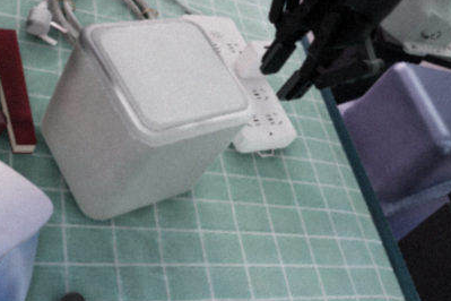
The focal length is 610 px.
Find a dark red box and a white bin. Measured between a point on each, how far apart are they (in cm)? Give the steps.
Dark red box: at (19, 118), depth ≈ 61.4 cm
White bin: at (135, 174), depth ≈ 55.4 cm
Gap in the image plane ≈ 13.8 cm
Depth gap = 61.4 - 55.4 = 6.0 cm
Distance = √(gap in the image plane² + depth gap²) = √(13.8² + 6.0²) = 15.0 cm
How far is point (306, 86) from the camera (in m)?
0.554
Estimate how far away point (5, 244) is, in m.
0.486
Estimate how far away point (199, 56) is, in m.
0.624
